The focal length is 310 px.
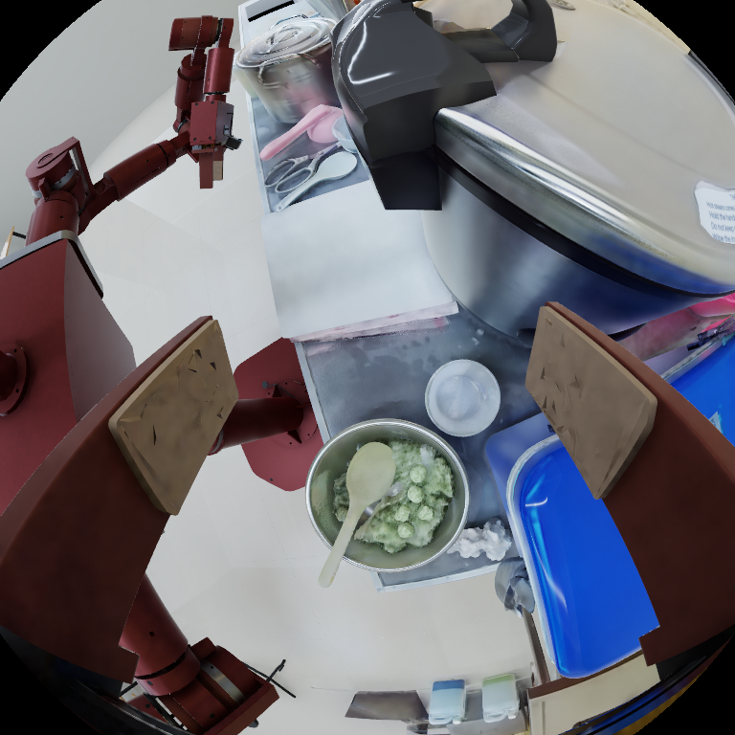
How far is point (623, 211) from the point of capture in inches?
4.06

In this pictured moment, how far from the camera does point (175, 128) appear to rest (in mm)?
460

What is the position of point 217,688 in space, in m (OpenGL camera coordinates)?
(-0.162, -0.347, -0.179)

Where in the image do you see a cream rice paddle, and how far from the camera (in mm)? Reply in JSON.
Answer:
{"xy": [371, 468], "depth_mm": 416}

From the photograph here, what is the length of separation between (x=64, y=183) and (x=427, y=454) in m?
0.705

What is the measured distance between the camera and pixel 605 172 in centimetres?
10.3

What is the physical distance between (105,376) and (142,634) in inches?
11.29

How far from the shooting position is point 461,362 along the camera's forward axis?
0.395m

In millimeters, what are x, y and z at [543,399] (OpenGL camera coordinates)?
(41, -7, -64)

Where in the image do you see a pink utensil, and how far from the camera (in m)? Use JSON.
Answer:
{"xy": [316, 122], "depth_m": 0.482}

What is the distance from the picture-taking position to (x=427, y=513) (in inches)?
15.44

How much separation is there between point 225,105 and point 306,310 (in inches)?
15.43

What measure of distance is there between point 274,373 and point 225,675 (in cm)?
105.4

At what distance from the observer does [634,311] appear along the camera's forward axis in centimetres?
17.5

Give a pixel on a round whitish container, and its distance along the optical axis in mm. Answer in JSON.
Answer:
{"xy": [473, 392], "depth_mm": 440}

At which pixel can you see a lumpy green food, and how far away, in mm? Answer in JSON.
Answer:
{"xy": [378, 531], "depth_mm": 404}

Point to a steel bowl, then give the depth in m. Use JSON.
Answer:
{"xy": [330, 528], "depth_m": 0.399}

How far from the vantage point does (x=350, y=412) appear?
0.468 m

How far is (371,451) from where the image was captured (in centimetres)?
42.2

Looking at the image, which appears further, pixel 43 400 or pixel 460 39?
pixel 43 400

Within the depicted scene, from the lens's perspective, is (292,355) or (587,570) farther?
(292,355)
